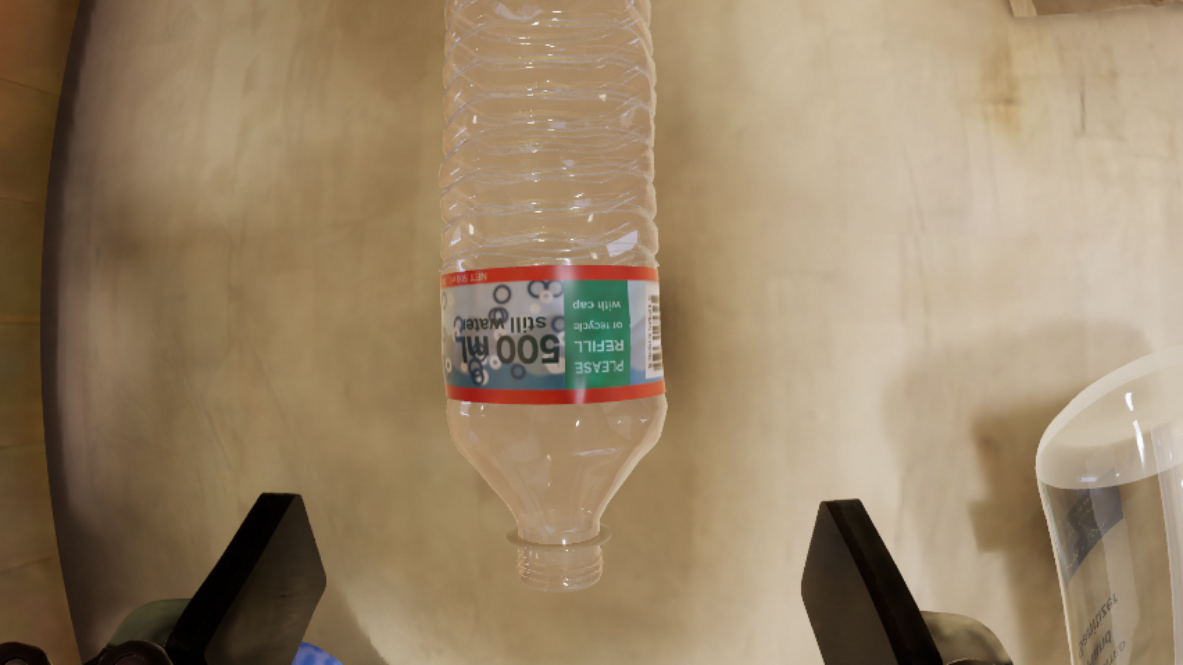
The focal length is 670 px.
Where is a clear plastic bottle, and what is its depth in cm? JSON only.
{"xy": [538, 152], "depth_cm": 16.3}
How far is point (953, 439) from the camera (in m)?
0.196
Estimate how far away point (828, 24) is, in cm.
20.2
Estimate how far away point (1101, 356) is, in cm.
18.2
